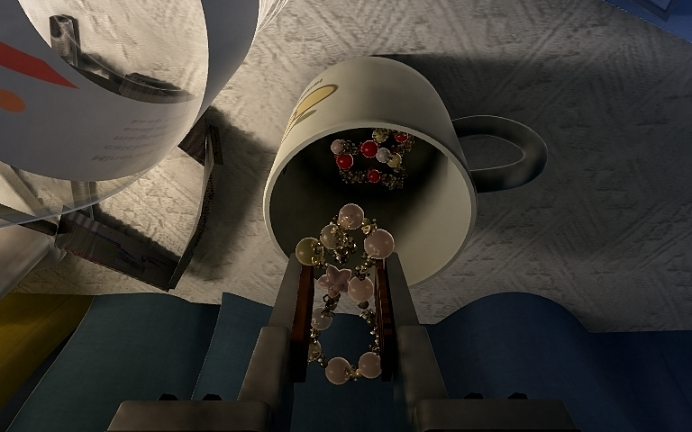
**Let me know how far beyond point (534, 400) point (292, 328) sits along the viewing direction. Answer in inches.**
Roughly 1.3 in.

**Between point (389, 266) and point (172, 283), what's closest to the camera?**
Point (389, 266).

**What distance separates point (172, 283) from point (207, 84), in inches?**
Roughly 9.1 in.

